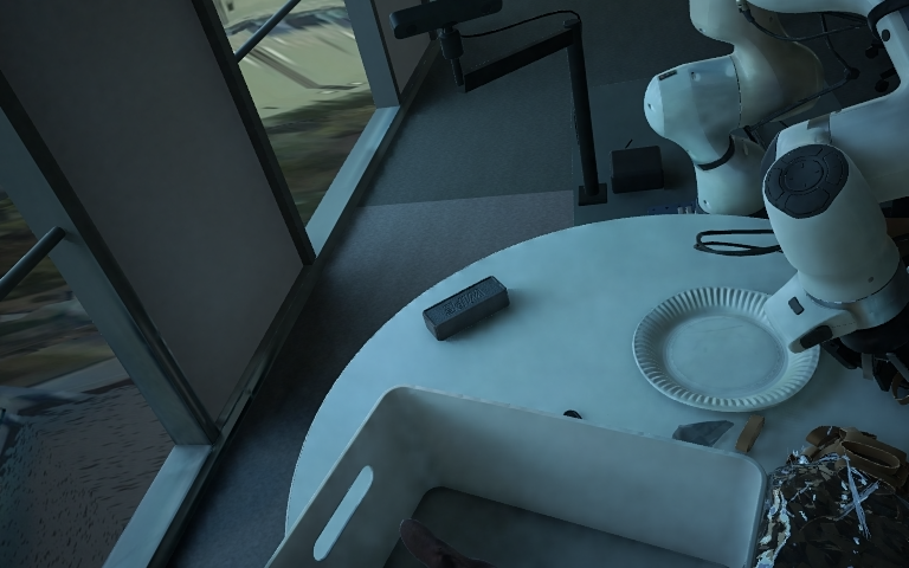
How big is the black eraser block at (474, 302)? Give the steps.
Actual size ≈ 13.0 cm
Endpoints: (427, 328), (505, 287)
Apparent size = √((505 - 427)² + (328 - 287)²) = 88 px
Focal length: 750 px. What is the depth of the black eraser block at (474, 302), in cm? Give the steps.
Depth = focal length × actual size / apparent size = 750 × 13.0 / 88 = 110.8 cm
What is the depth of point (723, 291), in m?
1.024
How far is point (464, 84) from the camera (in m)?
1.241
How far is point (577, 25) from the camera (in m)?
1.426
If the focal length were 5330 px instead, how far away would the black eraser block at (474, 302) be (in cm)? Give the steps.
Depth = focal length × actual size / apparent size = 5330 × 13.0 / 88 = 787.4 cm
